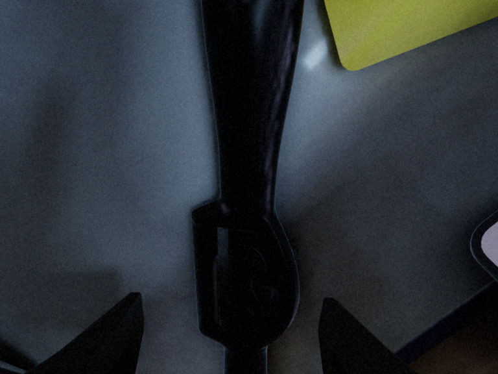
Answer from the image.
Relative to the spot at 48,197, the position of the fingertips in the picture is lower.
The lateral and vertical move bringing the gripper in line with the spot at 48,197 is 5.9 cm left and 2.7 cm up.
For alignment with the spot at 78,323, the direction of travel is left.
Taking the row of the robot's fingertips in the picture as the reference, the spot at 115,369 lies below it.
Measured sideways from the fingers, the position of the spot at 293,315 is 2.0 cm right.
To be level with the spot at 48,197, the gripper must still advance 2.3 cm.
